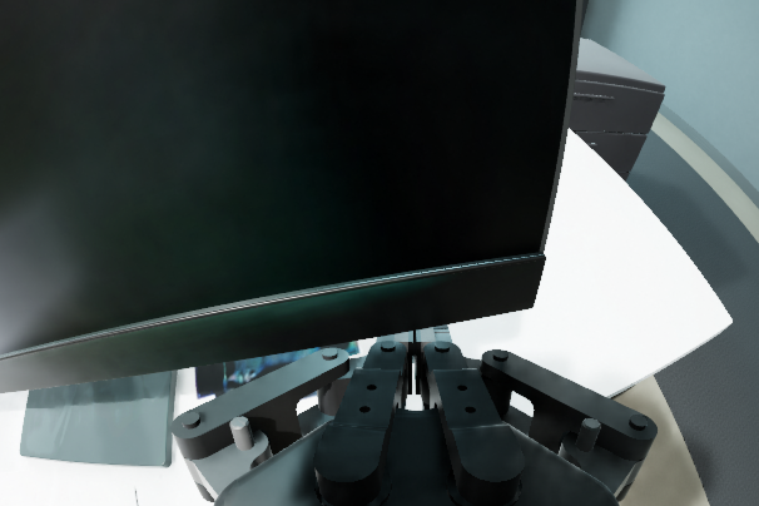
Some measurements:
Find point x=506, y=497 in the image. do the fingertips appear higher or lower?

higher

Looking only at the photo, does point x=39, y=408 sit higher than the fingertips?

no

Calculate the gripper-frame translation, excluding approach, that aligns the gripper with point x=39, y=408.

left by 15.5in / down by 4.4in

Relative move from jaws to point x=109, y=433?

left by 10.4in / down by 4.6in / forward by 1.1in

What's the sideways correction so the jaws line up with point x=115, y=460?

left by 9.8in

